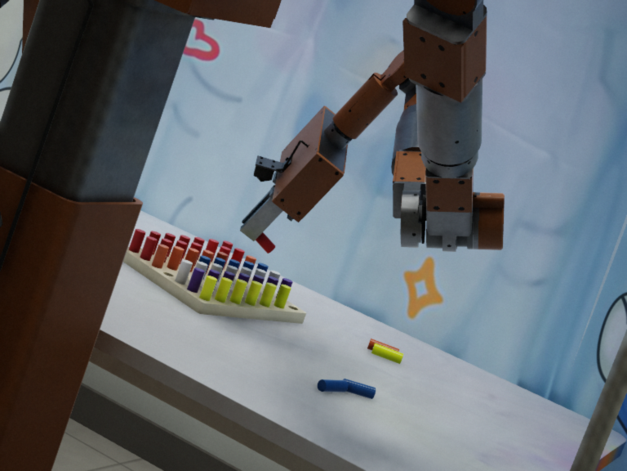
Measured point to point, the blue peg at (353, 386) and the loose yellow peg at (397, 357) are 0.2 meters apart.
Between the loose yellow peg at (397, 357) and the spot at pixel (1, 278), the greater distance from the camera belongs to the loose yellow peg at (397, 357).
Relative to the camera, the blue peg at (353, 386) sits at a depth of 2.2 meters.
Along the camera's viewing axis, the spot at pixel (429, 204) is 2.0 meters out.
